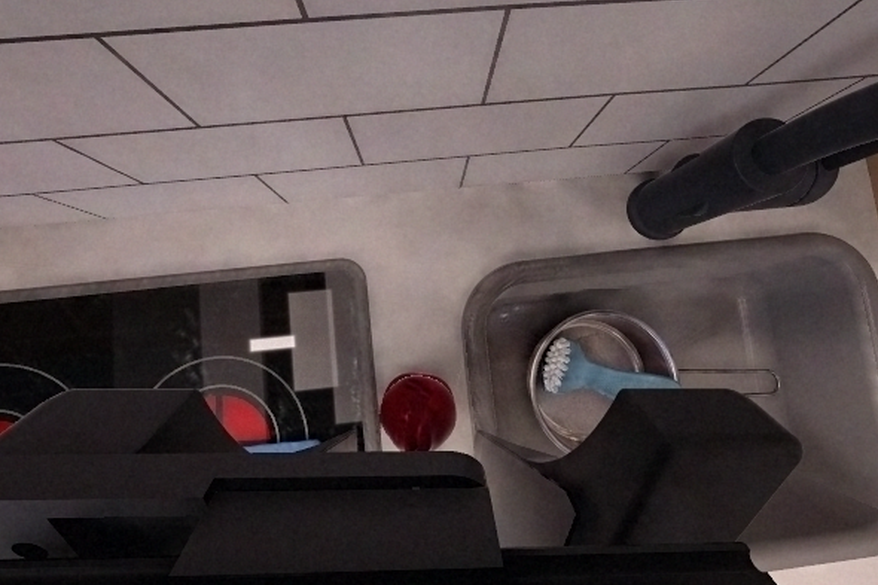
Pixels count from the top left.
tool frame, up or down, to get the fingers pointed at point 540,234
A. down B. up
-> B
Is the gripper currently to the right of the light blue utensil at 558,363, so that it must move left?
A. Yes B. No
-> B
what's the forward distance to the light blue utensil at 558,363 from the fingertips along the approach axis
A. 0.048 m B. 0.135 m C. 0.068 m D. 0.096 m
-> C
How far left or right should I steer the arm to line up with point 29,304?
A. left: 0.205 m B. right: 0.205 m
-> A
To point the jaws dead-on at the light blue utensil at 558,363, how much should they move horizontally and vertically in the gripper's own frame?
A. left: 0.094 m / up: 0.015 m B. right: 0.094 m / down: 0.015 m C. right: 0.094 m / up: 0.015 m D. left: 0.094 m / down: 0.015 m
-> B
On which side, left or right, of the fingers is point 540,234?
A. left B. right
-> B
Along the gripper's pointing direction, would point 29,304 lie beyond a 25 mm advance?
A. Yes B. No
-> A
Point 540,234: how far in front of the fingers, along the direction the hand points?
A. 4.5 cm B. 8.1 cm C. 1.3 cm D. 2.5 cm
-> B
